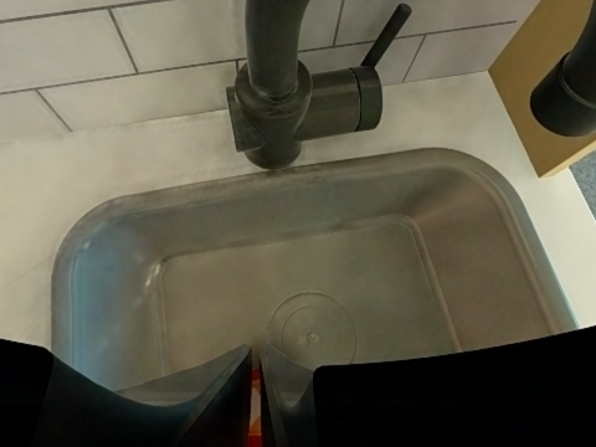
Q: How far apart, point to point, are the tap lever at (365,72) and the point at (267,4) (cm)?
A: approximately 7.6 cm
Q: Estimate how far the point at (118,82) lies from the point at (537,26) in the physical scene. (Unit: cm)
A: approximately 20.9 cm
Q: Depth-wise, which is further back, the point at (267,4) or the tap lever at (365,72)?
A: the tap lever at (365,72)
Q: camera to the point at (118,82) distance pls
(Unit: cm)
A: approximately 17.6 cm
